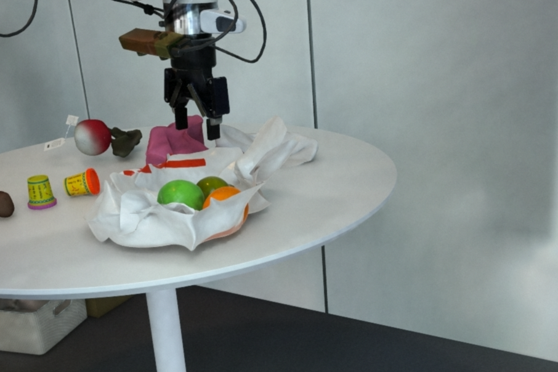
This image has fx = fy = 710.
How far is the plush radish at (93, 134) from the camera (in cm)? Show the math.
True span ≈ 7.9 cm
Endpoints: (91, 155), (95, 119)
Span in pixels = sqrt((95 - 91)^2 + (155 - 119)^2) = 36 px
Distance from the camera = focal length * true span / span in pixels = 710 * 7.9 / 36 = 155.8 cm
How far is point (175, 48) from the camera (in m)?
1.032
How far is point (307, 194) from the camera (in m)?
1.292
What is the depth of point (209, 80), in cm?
112.0
